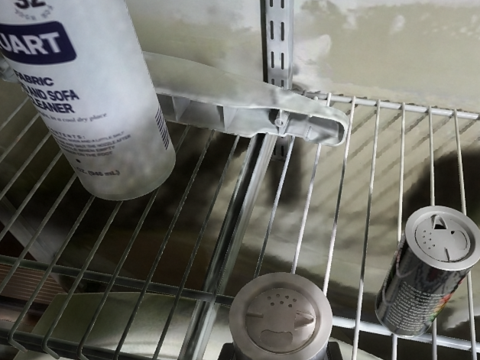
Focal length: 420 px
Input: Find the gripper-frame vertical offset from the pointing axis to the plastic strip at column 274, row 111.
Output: 0.135 m up
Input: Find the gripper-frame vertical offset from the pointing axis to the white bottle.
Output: 0.165 m up
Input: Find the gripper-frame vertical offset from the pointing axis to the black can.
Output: 0.023 m up
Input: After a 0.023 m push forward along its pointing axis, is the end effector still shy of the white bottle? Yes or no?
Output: Yes
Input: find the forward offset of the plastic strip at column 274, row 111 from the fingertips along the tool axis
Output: Around 0.228 m
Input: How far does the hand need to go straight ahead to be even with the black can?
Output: Around 0.028 m
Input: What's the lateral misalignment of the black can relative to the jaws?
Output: 0.077 m to the right
